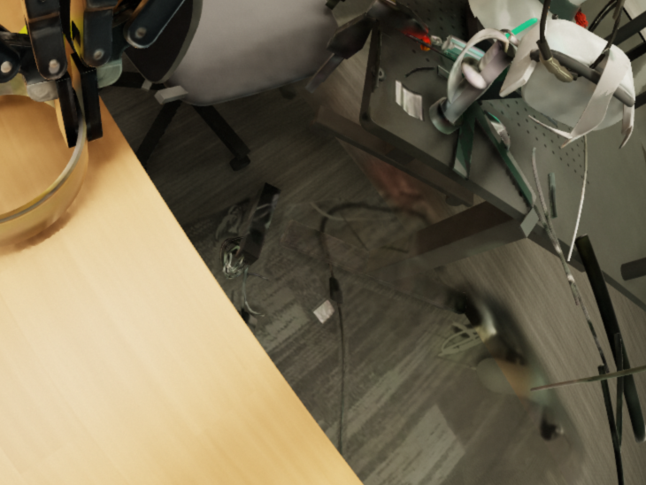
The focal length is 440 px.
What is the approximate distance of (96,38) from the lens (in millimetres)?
138

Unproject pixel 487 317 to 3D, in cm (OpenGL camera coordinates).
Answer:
(62.1, -28.0, -156.0)

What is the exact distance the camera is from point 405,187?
59.67 inches

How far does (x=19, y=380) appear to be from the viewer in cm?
15.9

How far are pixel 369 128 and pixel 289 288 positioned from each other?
76.8 centimetres

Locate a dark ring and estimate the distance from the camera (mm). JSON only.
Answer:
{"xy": [63, 189], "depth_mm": 158}

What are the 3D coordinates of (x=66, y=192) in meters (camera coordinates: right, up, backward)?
(-0.109, 0.021, -0.164)

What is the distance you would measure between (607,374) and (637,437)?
0.505 m

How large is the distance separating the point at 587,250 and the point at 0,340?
743 millimetres

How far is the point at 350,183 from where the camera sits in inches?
55.16

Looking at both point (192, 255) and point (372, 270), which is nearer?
point (192, 255)

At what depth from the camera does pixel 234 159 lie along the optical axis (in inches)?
46.11

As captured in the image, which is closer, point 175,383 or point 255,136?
point 175,383

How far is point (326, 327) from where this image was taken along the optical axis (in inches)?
48.38

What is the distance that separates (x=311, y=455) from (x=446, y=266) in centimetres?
137.0

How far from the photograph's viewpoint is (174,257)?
8.34 inches

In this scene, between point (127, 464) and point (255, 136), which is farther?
point (255, 136)

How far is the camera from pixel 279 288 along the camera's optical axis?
1.190 m
